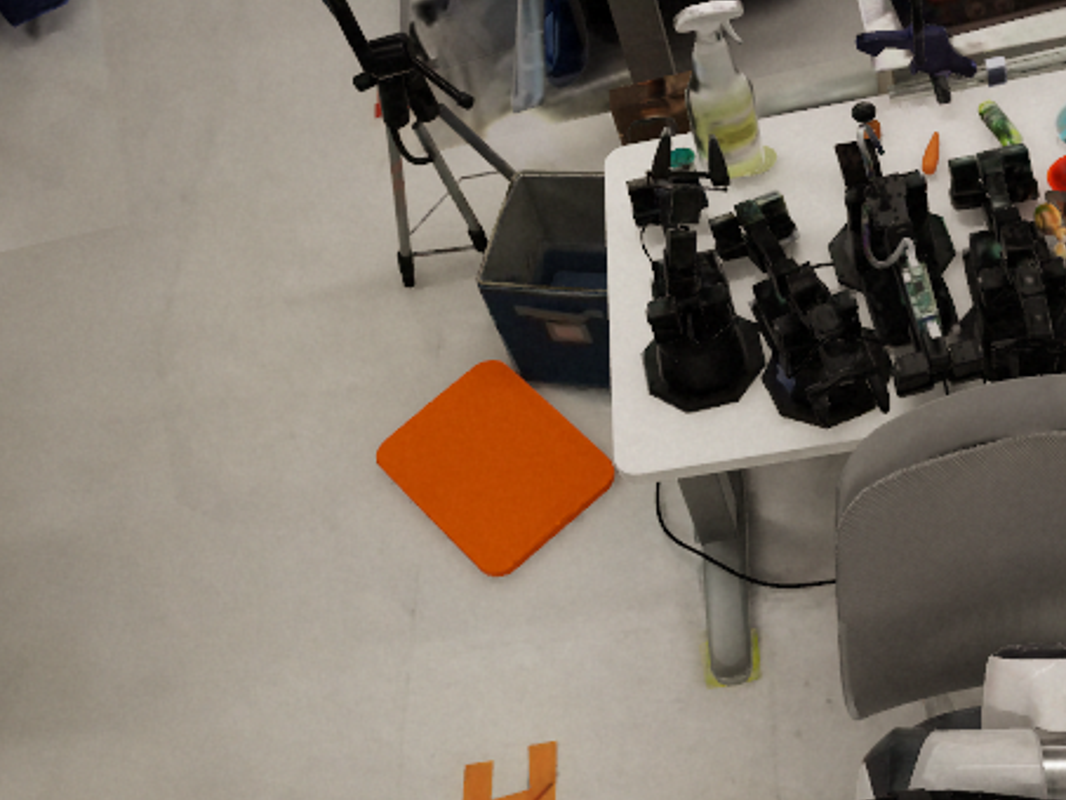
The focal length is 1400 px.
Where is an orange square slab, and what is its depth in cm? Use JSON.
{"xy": [448, 452], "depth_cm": 264.5}
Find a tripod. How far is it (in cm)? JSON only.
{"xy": [396, 62], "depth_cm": 239.3}
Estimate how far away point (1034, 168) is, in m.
1.887
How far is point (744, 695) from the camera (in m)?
2.258
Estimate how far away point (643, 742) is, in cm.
224.9
